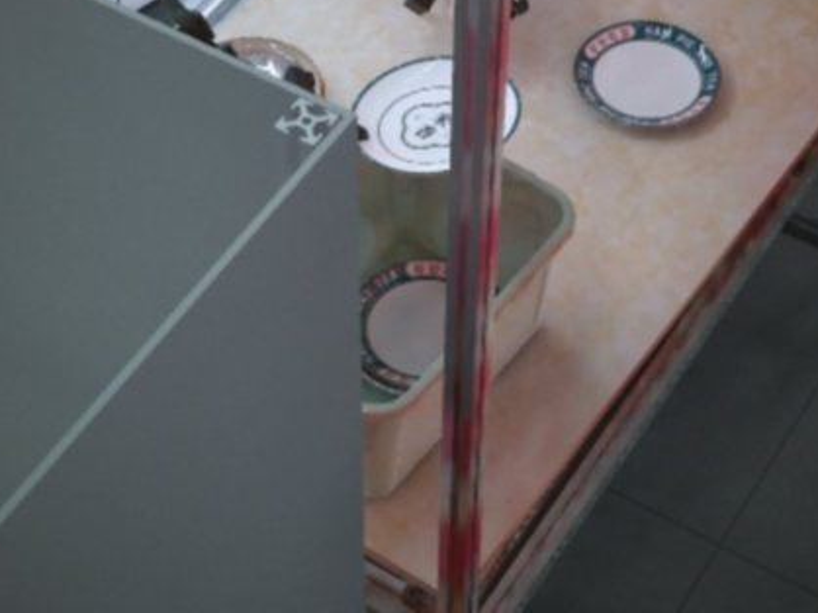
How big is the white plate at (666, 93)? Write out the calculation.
Real span ≈ 17.9 cm
Edge pixels: (573, 73), (722, 73)
Span in the image = 722 - 573 = 149 px
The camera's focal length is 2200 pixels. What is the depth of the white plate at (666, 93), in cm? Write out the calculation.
Distance from the camera = focal length × real span / span in the image = 2200 × 17.9 / 149 = 264.3 cm
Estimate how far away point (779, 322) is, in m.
3.401
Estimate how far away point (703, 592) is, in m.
3.095
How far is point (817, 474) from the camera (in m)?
3.219
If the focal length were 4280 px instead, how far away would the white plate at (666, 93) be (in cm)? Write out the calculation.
Distance from the camera = focal length × real span / span in the image = 4280 × 17.9 / 149 = 514.2 cm
